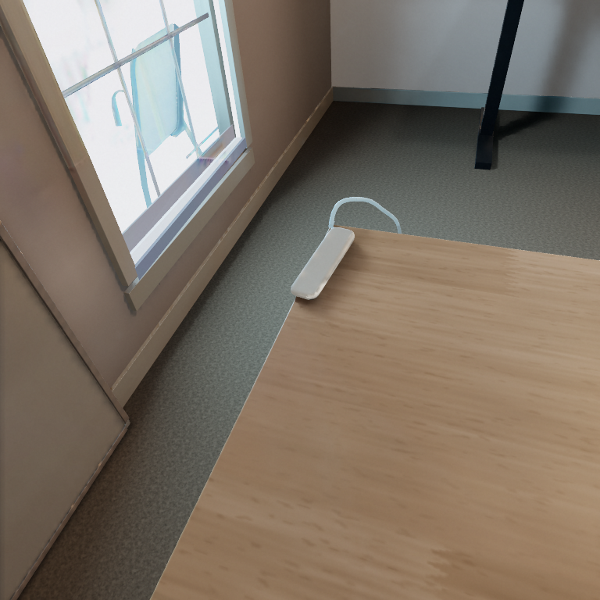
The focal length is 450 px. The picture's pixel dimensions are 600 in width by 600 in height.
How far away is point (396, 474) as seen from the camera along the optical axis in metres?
0.17

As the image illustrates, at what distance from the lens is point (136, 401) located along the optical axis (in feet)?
4.22

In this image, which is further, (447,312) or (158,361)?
(158,361)

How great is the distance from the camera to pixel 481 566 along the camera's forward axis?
149 millimetres

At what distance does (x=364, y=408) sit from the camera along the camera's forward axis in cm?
19.6

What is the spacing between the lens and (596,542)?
15.2cm

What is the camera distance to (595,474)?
0.17 metres

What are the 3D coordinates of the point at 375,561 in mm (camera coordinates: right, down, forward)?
(25, 88, 152)

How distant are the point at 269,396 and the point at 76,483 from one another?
42.57 inches

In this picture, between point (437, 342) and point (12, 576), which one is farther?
point (12, 576)

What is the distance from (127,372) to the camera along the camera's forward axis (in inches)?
49.76

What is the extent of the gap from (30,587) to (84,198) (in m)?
0.85

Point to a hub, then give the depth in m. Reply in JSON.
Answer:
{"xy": [306, 290], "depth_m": 0.247}

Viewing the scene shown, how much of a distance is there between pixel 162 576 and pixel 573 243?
1.86 meters

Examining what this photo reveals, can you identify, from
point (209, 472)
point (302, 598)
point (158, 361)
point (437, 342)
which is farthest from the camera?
point (158, 361)

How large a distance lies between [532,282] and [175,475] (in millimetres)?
1072

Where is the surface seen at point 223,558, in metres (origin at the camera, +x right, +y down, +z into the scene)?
(-0.027, 0.089, 0.155)

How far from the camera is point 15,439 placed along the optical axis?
893 millimetres
